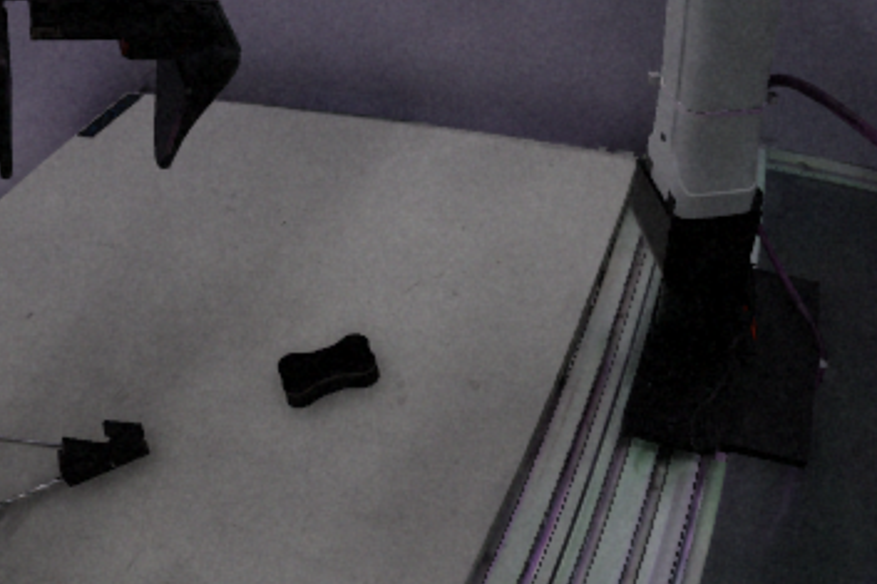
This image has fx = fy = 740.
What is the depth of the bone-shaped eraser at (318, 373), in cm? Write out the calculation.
Real size: about 7.1 cm
Opposite edges: (283, 385), (374, 355)
Size in the image = sqrt((374 - 283)^2 + (385 - 355)^2) = 96 px
Distance = focal length * real size / size in the image = 740 * 7.1 / 96 = 54.7 cm
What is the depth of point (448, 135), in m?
0.783
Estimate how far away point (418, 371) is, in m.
0.550
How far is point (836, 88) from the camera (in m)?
0.615
